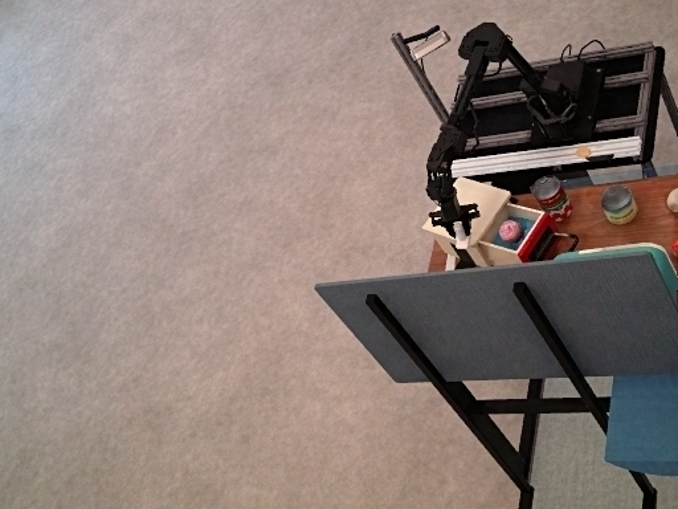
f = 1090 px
Which sits in front relative to the camera, pixel (481,481) or pixel (473,324)?
Pixel (473,324)
Find the depth of pixel (389,150). Give it in meters.
3.73 m
Say the depth of the yellow pineapple can at (624,211). Give it in meters.
2.20 m
Which is nearer to us in this shot, pixel (428,342) or pixel (548,44)?
Pixel (428,342)
What's the z-distance of pixel (364,493) from the camera, in meters?
2.96 m
Need depth of pixel (329,343) from the camera. Give it in meters.
3.34 m
